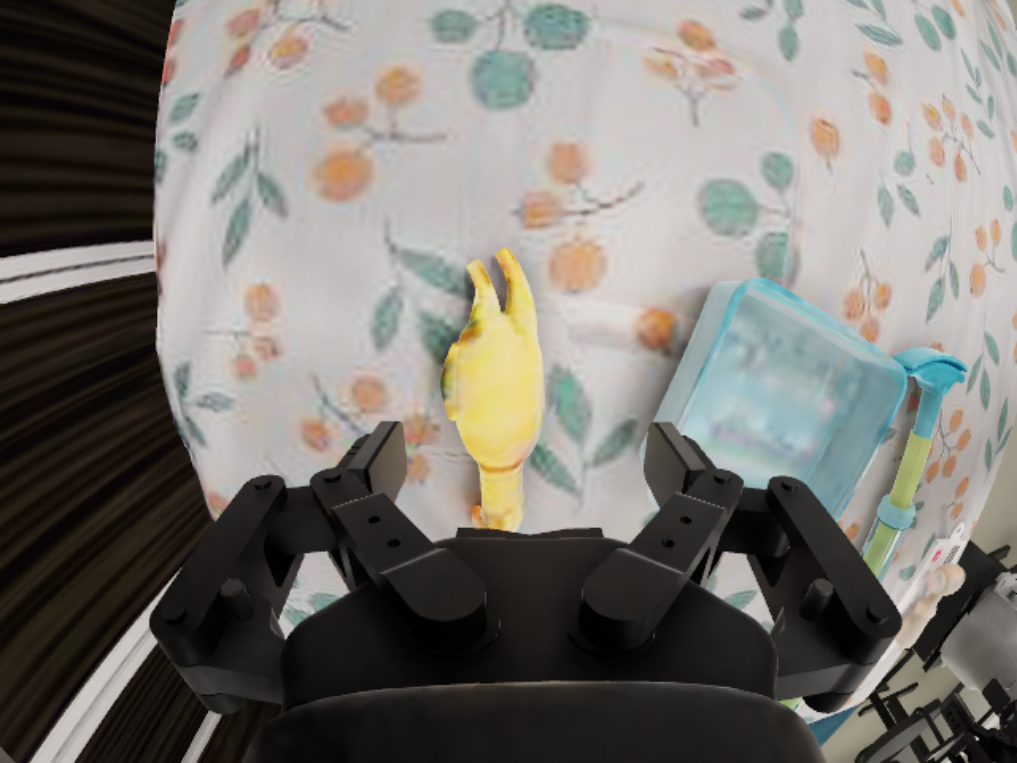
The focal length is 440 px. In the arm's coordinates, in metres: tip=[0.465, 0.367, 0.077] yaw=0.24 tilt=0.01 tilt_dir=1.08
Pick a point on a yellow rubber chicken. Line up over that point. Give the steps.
Yellow rubber chicken: at (504, 350)
Where the gripper would land: (524, 406)
Error right in the picture ≈ -0.008 m
Error up in the picture ≈ 0.025 m
Picture right, in the arm's axes = (cos(yaw), sin(yaw)) = (cos(0.24), sin(0.24)) = (0.971, 0.238)
Picture up, in the arm's axes = (-sin(yaw), cos(yaw)) = (-0.238, 0.971)
Move = error right * picture right + error up * picture up = -0.008 * (0.971, 0.238) + 0.025 * (-0.238, 0.971) = (-0.014, 0.022) m
Target = tip + move = (0.465, 0.367) + (-0.014, 0.022) = (0.451, 0.389) m
Length of the move = sqrt((-0.014)^2 + 0.022^2) = 0.026 m
Lined up already (within 0.02 m)? 0.026 >= 0.02, so no
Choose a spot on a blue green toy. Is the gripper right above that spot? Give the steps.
Blue green toy: at (889, 523)
Where the gripper would land: (524, 406)
Error right in the picture ≈ 0.270 m
Error up in the picture ≈ -0.101 m
Picture right, in the arm's axes = (cos(yaw), sin(yaw)) = (cos(0.24), sin(0.24)) = (0.971, 0.238)
Picture up, in the arm's axes = (-sin(yaw), cos(yaw)) = (-0.238, 0.971)
Move = error right * picture right + error up * picture up = 0.270 * (0.971, 0.238) + (-0.101) * (-0.238, 0.971) = (0.286, -0.034) m
Target = tip + move = (0.465, 0.367) + (0.286, -0.034) = (0.751, 0.333) m
Length of the move = sqrt(0.286^2 + (-0.034)^2) = 0.288 m
Lined up (within 0.02 m)? 0.288 >= 0.02, so no
